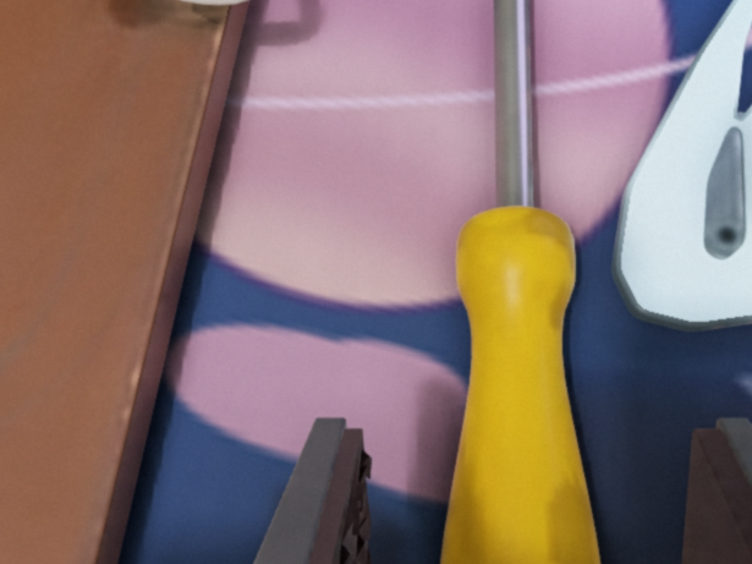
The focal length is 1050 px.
Which one, up or down in the camera frame, makes the tool point straight at the long yellow screwdriver?
down
what sideways move puts the gripper in line with the spot at pixel (396, 129)? Use cm. A rough figure will do.
left 2
How far up or down in the gripper frame must the TCP shift to be aligned with the spot at pixel (396, 129)? Use cm. A rough figure will do.
up 3
